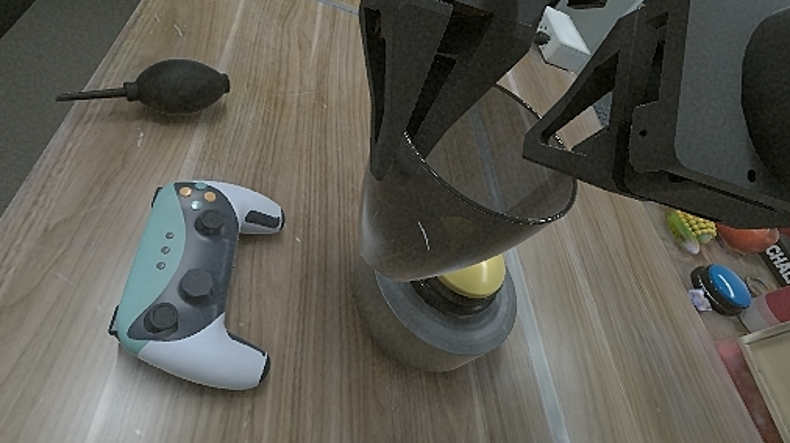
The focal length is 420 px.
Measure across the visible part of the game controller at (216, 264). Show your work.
Physical size: about 14.8 cm
Edge pixels: (179, 377), (243, 187)
Size in pixels = sqrt((243 - 179)^2 + (377 - 187)^2) = 200 px
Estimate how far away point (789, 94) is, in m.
0.109
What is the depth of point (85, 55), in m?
1.573
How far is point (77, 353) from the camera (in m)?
0.278
